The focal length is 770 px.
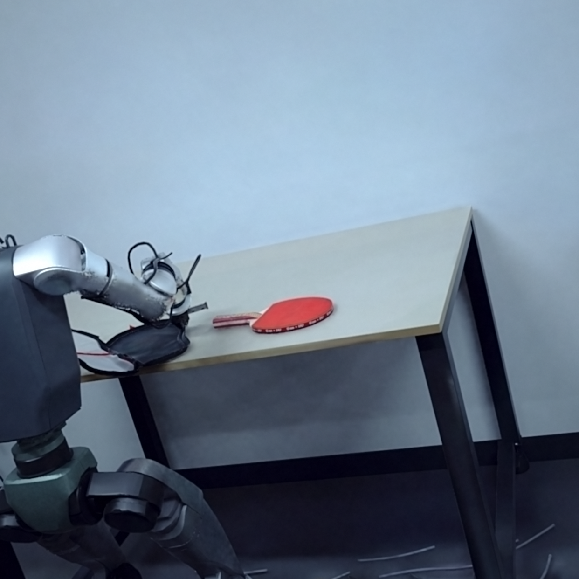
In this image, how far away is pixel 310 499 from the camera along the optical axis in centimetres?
234.9

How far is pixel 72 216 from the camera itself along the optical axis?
2.365 meters

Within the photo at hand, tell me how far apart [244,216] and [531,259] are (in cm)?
79.5

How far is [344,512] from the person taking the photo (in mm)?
2237

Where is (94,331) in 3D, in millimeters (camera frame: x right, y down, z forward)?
(-458, 99, 1827)

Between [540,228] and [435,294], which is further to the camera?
[540,228]

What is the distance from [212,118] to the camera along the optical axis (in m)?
2.133

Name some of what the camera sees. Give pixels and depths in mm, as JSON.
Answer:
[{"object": "red table tennis paddle", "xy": [319, 311], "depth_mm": 1477}]

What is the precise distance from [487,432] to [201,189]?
108.1 cm

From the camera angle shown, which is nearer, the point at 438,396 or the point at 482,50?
the point at 438,396

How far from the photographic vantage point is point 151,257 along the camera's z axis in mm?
1433

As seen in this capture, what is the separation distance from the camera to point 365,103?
200.5 centimetres

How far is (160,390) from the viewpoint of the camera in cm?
250.2

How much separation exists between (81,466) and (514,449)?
1.315 meters

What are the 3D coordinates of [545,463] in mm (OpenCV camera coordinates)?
(725, 494, 2195)

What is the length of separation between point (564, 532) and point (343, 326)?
927mm

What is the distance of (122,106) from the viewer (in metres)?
2.194

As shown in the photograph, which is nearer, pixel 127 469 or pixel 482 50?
pixel 127 469
